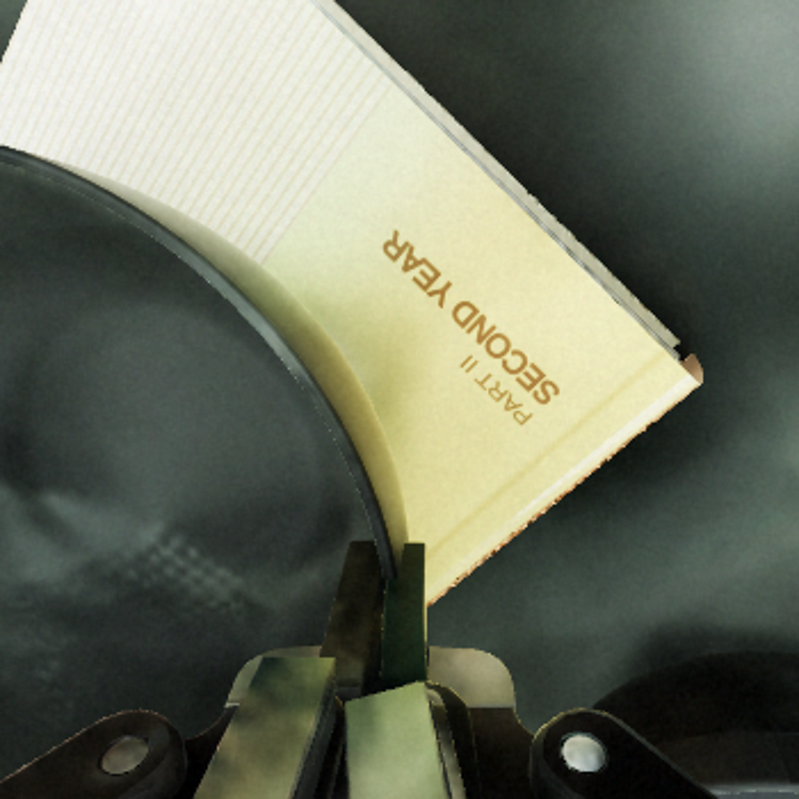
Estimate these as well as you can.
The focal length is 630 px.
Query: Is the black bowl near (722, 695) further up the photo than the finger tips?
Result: no
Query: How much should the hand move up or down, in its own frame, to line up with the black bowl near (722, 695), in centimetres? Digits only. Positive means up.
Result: -5.3
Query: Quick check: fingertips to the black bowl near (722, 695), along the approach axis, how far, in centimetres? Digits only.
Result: 2.7
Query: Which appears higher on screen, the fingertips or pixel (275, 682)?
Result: the fingertips
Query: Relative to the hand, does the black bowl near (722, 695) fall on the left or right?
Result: right
